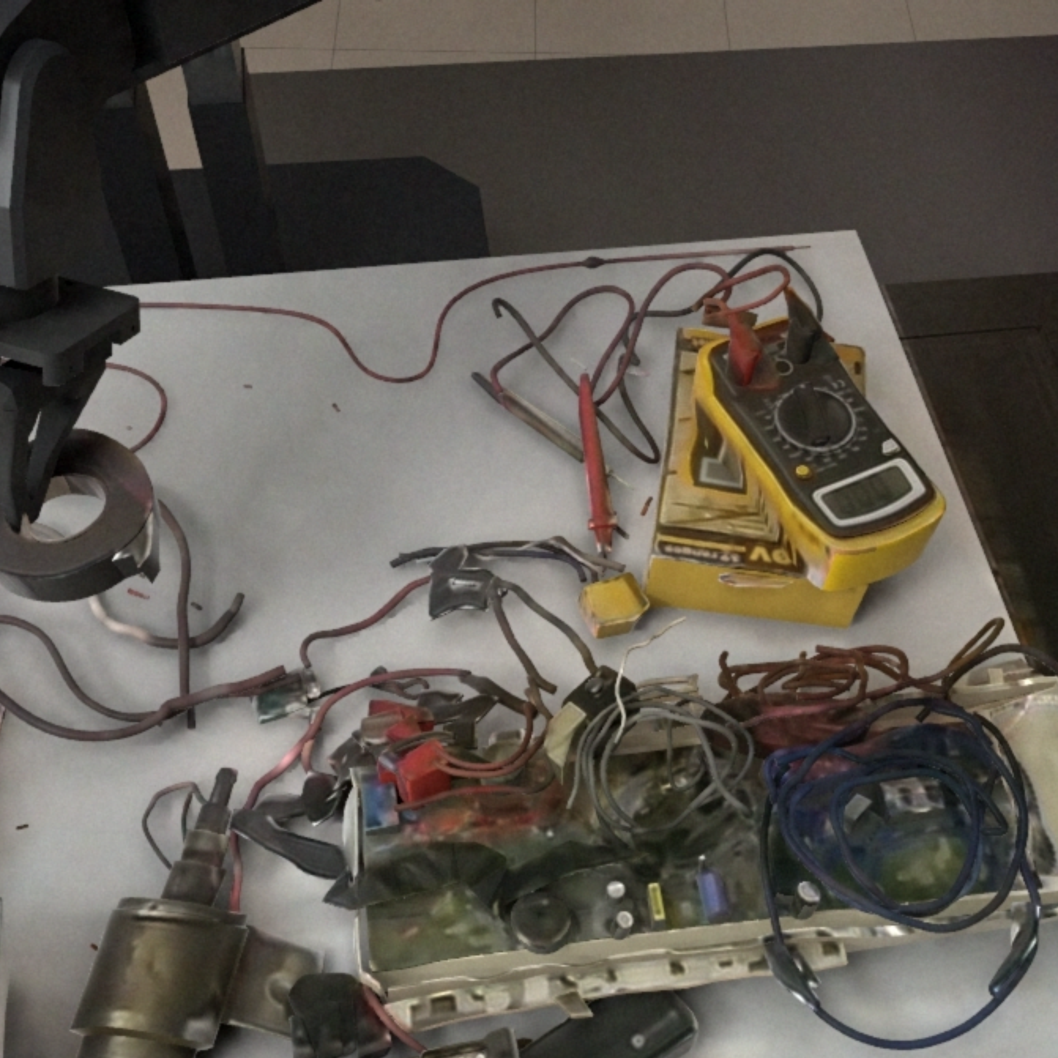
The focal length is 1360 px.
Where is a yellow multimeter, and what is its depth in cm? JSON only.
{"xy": [823, 462], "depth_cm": 66.6}
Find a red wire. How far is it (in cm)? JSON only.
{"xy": [595, 260], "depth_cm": 83.6}
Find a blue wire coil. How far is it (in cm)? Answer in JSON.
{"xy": [951, 757], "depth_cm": 62.0}
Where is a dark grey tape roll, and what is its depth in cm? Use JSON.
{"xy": [104, 458], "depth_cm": 58.4}
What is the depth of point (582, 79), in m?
2.180
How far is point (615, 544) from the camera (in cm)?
73.0
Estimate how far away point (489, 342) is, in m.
0.801
